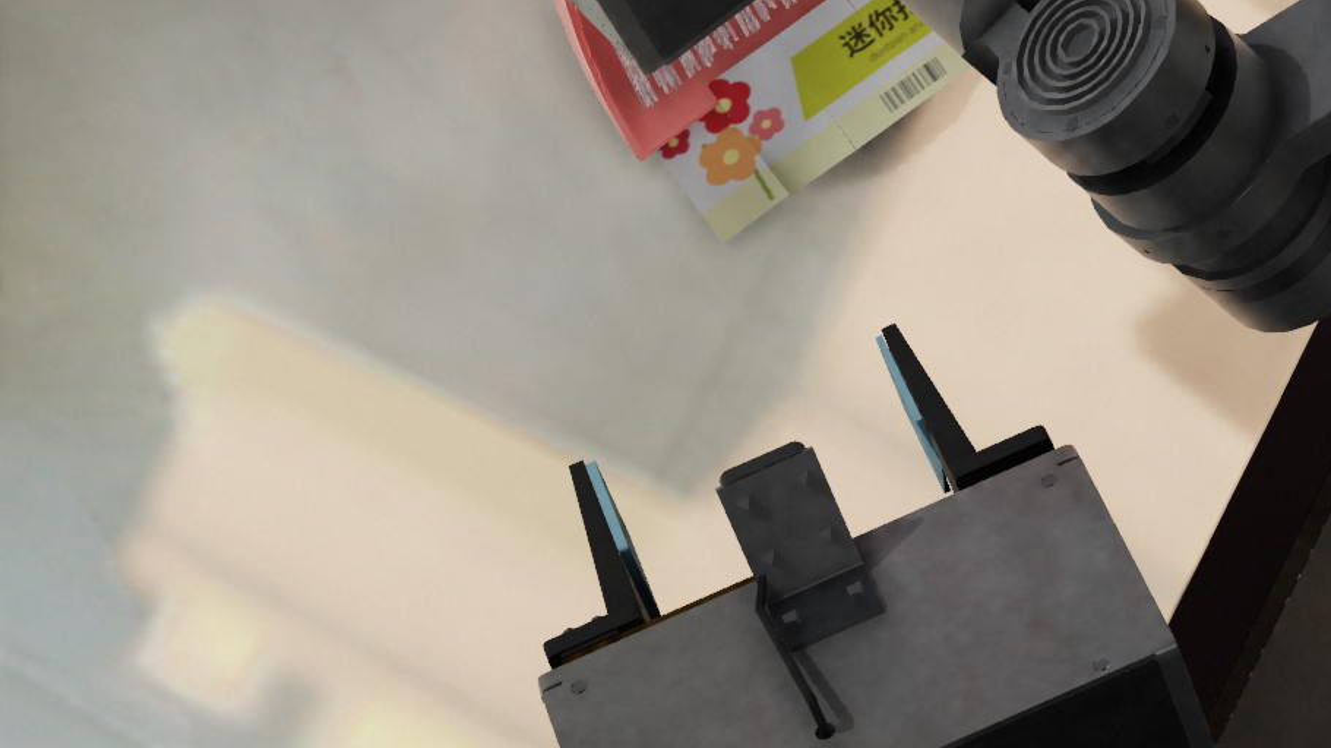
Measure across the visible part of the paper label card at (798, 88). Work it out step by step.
True span ≈ 4.0 cm
Opposite edges: (766, 42), (847, 156)
Span in pixels = √((847 − 766)² + (156 − 42)²) = 140 px
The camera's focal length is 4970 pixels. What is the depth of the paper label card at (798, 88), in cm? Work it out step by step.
Distance = focal length × true span ÷ span in pixels = 4970 × 4.0 ÷ 140 = 142.0 cm
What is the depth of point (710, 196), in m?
1.439
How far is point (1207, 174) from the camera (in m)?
1.152
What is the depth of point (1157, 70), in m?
1.132
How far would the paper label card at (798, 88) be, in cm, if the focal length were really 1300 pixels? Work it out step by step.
Distance = focal length × true span ÷ span in pixels = 1300 × 4.0 ÷ 140 = 37.1 cm
